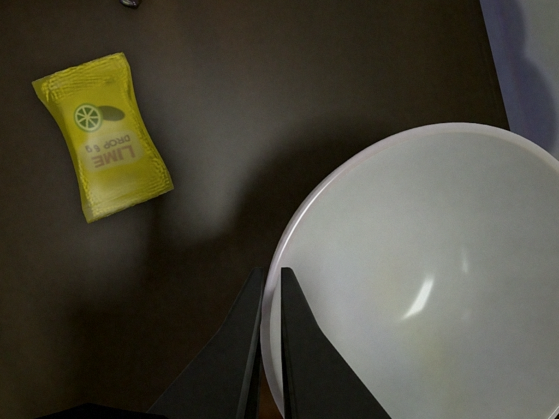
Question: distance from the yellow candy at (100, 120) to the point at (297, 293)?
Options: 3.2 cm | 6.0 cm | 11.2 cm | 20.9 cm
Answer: 11.2 cm

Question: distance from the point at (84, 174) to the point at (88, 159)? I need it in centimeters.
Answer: 0.7 cm

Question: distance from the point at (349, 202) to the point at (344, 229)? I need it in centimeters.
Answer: 1.2 cm

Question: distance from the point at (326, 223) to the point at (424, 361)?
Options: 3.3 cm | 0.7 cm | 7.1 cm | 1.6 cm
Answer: 7.1 cm

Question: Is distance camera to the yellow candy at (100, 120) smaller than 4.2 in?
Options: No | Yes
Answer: No

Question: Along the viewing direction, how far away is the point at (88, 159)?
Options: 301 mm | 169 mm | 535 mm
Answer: 169 mm

